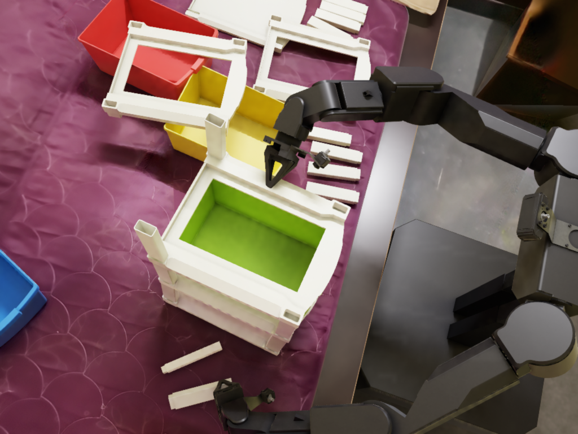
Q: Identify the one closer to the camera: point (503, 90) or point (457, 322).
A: point (457, 322)
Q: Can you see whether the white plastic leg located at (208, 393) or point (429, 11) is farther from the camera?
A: point (429, 11)
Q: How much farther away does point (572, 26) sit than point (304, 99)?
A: 99 centimetres
